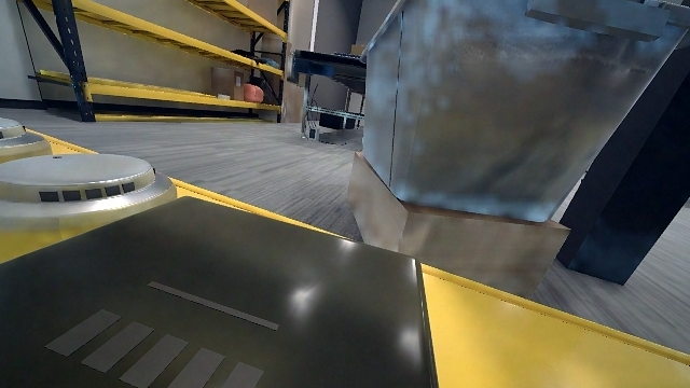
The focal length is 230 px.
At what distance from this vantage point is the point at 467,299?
6.20 inches

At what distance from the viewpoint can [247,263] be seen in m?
0.072

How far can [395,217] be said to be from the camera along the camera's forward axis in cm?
45.3

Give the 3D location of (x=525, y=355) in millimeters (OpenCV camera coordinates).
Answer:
(98, 87, 124)

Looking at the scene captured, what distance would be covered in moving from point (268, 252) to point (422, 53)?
374mm

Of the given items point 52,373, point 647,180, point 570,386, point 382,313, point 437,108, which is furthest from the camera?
point 647,180

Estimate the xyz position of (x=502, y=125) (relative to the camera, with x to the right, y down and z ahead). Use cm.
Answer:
(25.8, -11.2, 37.4)

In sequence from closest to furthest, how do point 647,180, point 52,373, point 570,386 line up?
1. point 52,373
2. point 570,386
3. point 647,180

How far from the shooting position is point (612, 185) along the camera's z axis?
62.2 centimetres

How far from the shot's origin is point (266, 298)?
0.061 metres

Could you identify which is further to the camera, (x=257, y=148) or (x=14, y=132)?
(x=257, y=148)

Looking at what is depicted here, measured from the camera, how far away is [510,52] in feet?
1.079

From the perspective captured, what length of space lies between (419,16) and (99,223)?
1.387 feet

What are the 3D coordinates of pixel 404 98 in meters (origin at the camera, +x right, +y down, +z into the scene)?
(0.103, -0.164, 0.394)

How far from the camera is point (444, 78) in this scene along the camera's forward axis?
338 millimetres

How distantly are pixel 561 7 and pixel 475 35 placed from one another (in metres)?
0.091

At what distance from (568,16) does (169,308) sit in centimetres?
46.3

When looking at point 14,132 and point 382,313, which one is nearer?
point 382,313

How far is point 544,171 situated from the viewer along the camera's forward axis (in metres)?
0.417

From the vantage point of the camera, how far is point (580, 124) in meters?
0.381

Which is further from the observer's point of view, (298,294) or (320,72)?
(320,72)

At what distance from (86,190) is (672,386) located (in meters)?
0.335

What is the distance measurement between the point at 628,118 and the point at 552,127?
1.706ft
